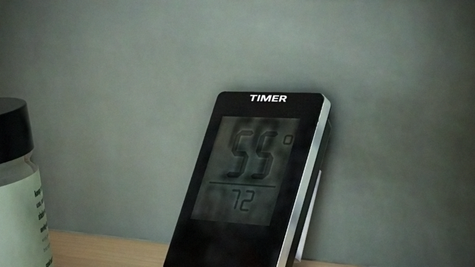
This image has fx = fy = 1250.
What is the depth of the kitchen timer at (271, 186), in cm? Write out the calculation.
Real size: about 5.8 cm
Edges: (193, 168), (315, 197)
Apparent size = sqrt((315 - 193)^2 + (197 - 168)^2) = 125 px
Depth = focal length * real size / apparent size = 1250 * 5.8 / 125 = 58.0 cm
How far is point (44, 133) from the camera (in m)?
0.69
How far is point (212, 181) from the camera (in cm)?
56.9
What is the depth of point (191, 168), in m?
0.63
